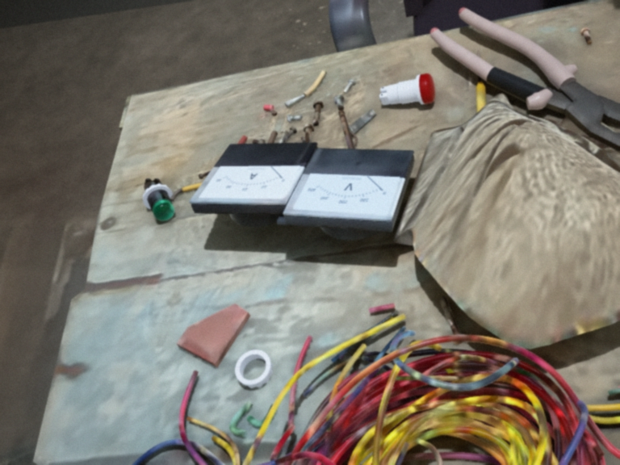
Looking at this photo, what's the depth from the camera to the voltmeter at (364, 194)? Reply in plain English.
The image puts the voltmeter at (364, 194) at a depth of 0.527 metres.
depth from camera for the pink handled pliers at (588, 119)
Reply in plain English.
Measured from the camera, the pink handled pliers at (588, 119) are 0.556 metres away.
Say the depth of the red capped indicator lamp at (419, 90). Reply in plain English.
The z-distance from the camera to the red capped indicator lamp at (419, 90) is 0.618 metres.
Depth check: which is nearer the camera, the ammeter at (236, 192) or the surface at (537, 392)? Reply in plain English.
Looking at the ammeter at (236, 192) and the surface at (537, 392), the camera sits closer to the surface at (537, 392).
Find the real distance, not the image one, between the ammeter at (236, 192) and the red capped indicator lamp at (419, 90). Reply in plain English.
Measured point to point, the ammeter at (236, 192) and the red capped indicator lamp at (419, 90) are 0.196 metres apart.
